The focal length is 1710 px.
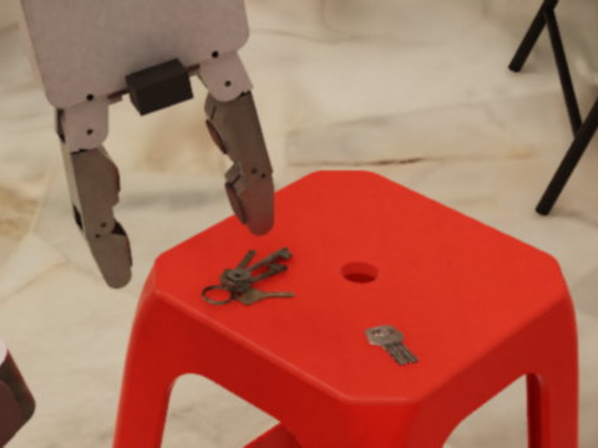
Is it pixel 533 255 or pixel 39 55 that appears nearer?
pixel 39 55

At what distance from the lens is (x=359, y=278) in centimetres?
163.2

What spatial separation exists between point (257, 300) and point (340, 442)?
145 mm

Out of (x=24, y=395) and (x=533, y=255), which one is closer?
(x=24, y=395)

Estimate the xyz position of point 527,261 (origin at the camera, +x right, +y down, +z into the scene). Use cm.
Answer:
(19.2, 3.2, 143.3)

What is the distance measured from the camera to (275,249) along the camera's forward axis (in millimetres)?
1431

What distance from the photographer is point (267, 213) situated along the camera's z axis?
1.32m

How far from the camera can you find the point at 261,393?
1326 mm

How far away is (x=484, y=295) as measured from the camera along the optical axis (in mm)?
1387

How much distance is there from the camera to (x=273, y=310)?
135.5 centimetres

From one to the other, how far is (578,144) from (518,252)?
88.0cm

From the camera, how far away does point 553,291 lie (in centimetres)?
139.6

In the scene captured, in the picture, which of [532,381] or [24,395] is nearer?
[24,395]

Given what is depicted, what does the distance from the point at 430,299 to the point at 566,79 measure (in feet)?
3.73

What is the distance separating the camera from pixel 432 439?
130.7cm

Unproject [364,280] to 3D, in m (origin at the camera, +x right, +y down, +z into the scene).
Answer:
(0.062, 0.054, 1.628)

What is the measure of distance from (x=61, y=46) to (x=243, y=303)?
0.29 meters
